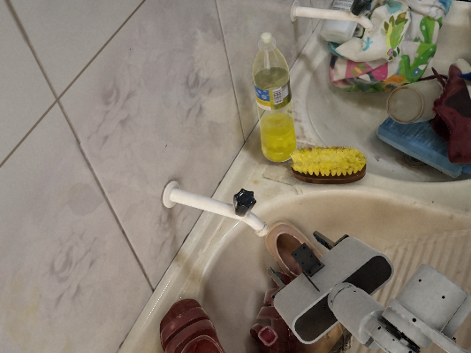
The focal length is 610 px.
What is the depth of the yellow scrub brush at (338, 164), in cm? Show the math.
True span ≈ 12.2 cm
Endpoints: (290, 164), (365, 164)
Apparent span = 365 - 290 = 75 px
Distance = focal length * true span / apparent span = 610 * 12.2 / 75 = 99.2 cm
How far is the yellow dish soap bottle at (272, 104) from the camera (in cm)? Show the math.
True span ≈ 5.7 cm
Endpoints: (257, 107), (292, 102)
Apparent span = sqrt((292 - 257)^2 + (107 - 102)^2) = 35 px
Distance = focal length * true span / apparent span = 610 * 5.7 / 35 = 99.3 cm
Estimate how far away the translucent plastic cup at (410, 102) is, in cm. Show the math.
True span ≈ 9.9 cm
Endpoints: (386, 107), (438, 98)
Apparent span = sqrt((438 - 386)^2 + (107 - 98)^2) = 53 px
Distance = focal length * true span / apparent span = 610 * 9.9 / 53 = 113.9 cm
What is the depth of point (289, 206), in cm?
103.1
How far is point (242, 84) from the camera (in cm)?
100.5
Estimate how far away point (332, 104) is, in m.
1.271
